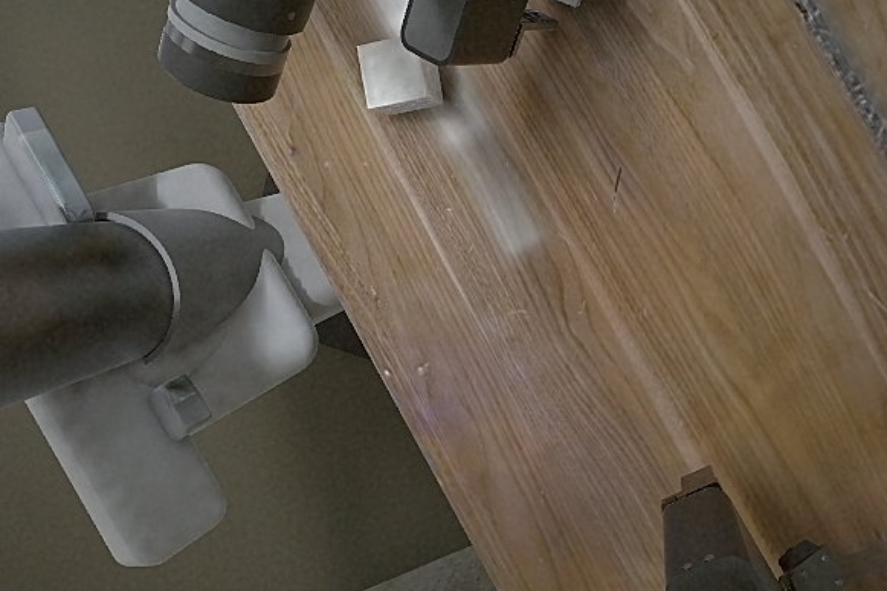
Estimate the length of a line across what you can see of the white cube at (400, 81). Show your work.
True size ≈ 6.6 cm
Edge pixels: (393, 38), (406, 111)
Size in pixels = √((406 - 393)² + (111 - 38)²) = 74 px
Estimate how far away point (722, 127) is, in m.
0.55
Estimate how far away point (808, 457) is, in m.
0.56
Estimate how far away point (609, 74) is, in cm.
56.0
